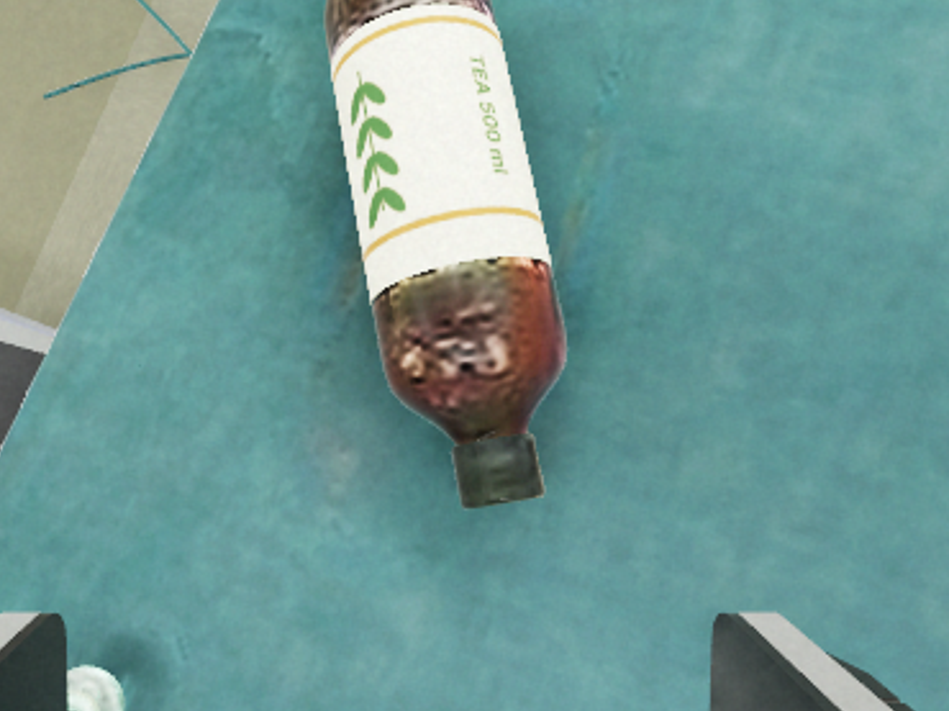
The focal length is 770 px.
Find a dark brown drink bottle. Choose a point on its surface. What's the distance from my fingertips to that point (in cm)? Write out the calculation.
Where the fingertips would meet: pixel (388, 661), depth ≈ 10.7 cm
Dark brown drink bottle: pixel (427, 247), depth ≈ 24.3 cm
Ahead = object depth - fingertip depth = 24.3 - 10.7 = 13.6 cm
Right of the fingertips ≈ 1.1 cm
Down from the fingertips ≈ -7.5 cm
Total distance = √(ahead² + right² + down²) = √(13.6² + 1.1² + (-7.5)²) = 15.6 cm
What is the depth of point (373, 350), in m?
0.306
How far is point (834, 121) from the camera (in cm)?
29.3
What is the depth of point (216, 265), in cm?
32.4
